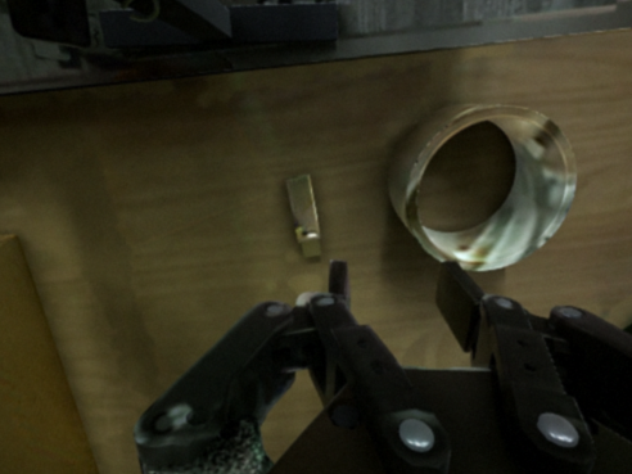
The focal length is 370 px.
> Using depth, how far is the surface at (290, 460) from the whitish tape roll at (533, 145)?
21.2 centimeters or so.
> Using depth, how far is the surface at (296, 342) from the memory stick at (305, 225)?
13.7 centimeters or so.
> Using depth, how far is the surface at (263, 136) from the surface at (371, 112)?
6.9 centimeters or so.
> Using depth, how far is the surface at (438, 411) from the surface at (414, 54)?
20.2 centimeters or so.
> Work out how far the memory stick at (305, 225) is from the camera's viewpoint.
24.6 centimeters.
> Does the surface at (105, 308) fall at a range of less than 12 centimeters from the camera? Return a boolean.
false
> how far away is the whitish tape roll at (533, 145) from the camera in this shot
21.1 centimeters or so.
